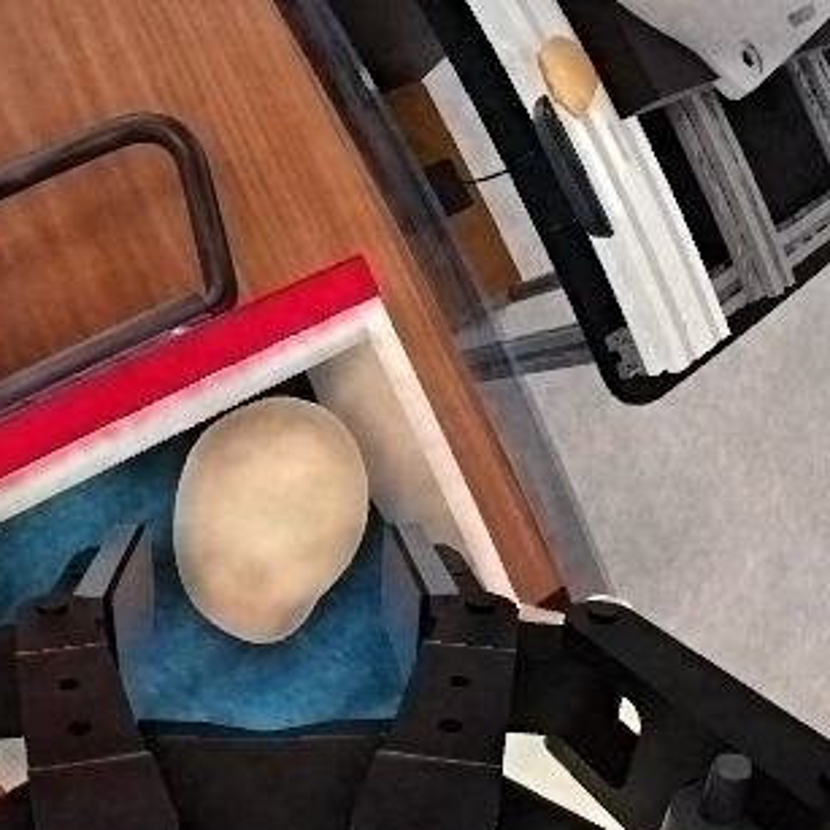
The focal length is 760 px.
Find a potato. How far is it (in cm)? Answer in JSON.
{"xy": [269, 547], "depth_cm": 14.8}
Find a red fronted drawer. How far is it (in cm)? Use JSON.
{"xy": [236, 360], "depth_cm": 14.1}
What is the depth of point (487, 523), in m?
0.25
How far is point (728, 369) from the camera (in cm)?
118.1
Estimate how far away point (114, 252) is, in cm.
21.9
